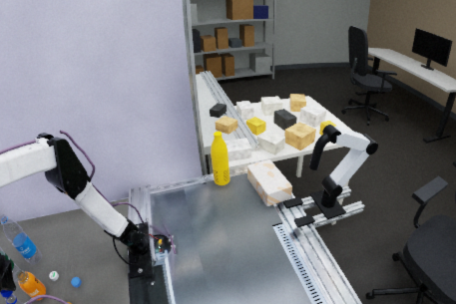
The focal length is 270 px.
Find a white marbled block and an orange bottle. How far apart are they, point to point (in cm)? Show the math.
White marbled block: at (265, 141), depth ≈ 123.2 cm
Orange bottle: at (27, 284), depth ≈ 52.0 cm
Difference across the image ≈ 85.1 cm
Depth difference = 123.2 − 52.0 = 71.2 cm
Distance = √(difference across the image² + depth difference²) = √(85.1² + 71.2²) = 111.0 cm
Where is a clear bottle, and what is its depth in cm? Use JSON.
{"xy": [21, 237], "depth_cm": 60.0}
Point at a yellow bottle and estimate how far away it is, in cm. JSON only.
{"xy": [218, 159], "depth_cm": 92.4}
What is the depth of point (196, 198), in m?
0.949
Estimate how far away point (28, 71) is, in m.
0.592
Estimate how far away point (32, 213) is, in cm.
87.8
